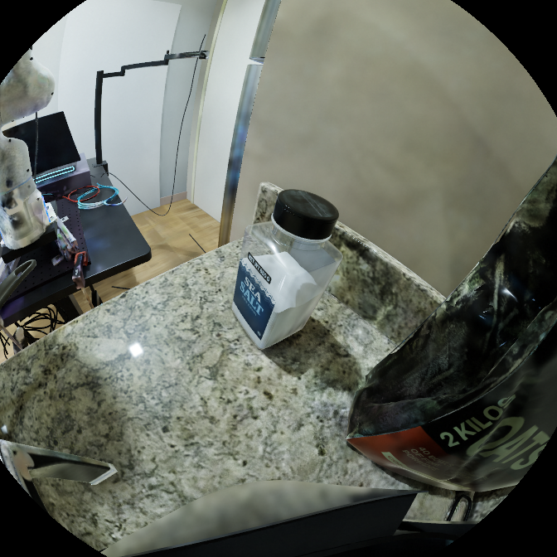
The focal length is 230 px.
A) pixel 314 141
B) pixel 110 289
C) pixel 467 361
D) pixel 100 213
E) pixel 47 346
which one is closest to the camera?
pixel 467 361

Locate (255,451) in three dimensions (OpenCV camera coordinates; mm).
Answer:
(-20, 168, 173)

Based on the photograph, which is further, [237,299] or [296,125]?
[296,125]

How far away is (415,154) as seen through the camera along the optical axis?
0.20 metres

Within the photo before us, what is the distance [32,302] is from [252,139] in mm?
567

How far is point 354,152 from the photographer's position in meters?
0.25

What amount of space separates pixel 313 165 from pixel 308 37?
21.0 centimetres

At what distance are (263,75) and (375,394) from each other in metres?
0.48

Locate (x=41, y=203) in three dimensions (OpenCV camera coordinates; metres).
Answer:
(-0.543, -0.169, 0.289)

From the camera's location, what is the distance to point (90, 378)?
0.546 feet

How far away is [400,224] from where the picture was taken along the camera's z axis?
0.844 ft

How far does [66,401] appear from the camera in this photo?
5.35 inches

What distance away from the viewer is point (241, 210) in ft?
1.43

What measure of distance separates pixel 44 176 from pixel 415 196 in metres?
1.09

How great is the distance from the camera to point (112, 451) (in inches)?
4.97

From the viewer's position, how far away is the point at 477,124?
0.14m

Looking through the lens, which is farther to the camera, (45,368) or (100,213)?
(100,213)
